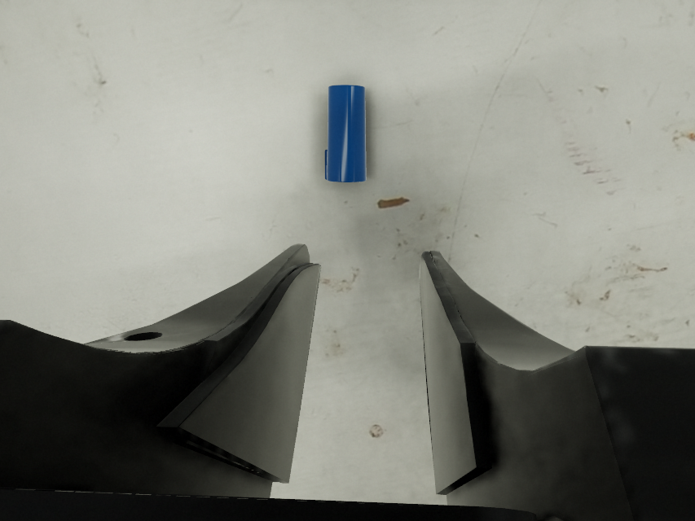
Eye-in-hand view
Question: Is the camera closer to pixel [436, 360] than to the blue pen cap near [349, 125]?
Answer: Yes

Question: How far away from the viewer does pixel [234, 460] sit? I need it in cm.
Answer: Roughly 8.4 cm

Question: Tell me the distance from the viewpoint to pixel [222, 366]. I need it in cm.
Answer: Roughly 7.6 cm

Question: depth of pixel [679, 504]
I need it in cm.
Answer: Roughly 2.8 cm

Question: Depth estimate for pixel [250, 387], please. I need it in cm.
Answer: Roughly 8.5 cm

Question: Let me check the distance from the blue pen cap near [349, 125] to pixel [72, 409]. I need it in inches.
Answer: Roughly 5.8 in

